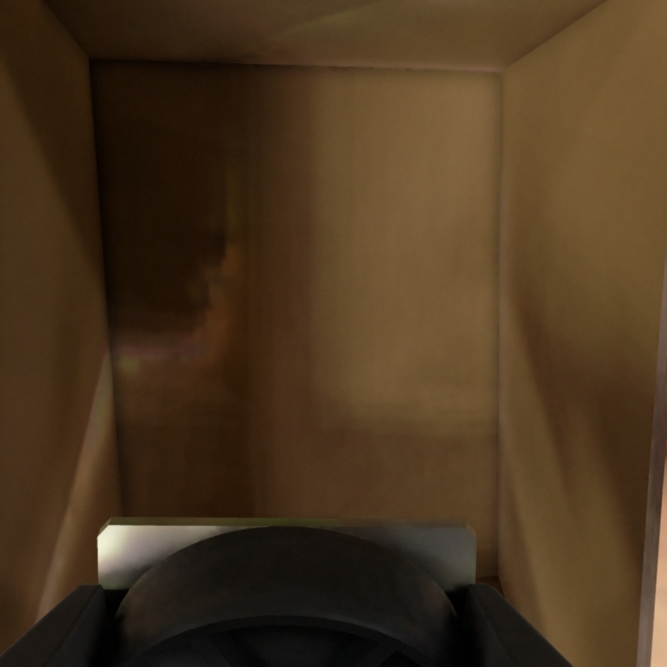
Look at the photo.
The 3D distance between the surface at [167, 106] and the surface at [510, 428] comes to 6 inches.
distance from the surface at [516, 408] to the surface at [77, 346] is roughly 5 inches
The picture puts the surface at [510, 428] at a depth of 9 inches.
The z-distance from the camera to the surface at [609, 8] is 6 inches.
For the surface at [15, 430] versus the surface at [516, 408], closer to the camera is the surface at [15, 430].
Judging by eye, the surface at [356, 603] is 3 inches from the camera.
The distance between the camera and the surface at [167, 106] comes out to 9 inches.
